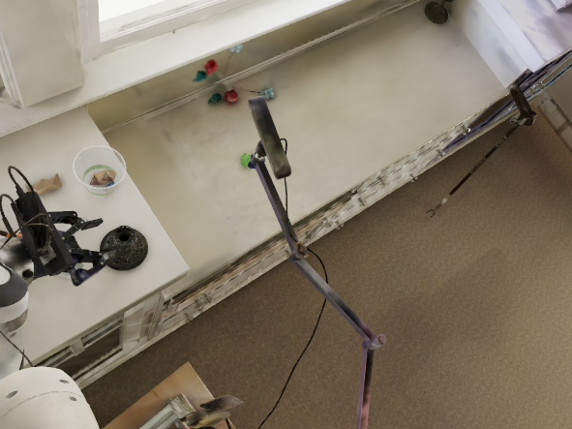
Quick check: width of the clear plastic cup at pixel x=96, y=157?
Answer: Roughly 10.0 cm
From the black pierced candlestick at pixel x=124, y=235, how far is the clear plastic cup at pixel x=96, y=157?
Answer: Roughly 17.4 cm
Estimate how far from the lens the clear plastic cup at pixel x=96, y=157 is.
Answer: Roughly 120.6 cm
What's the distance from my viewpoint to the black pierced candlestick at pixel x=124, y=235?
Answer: Roughly 118.2 cm
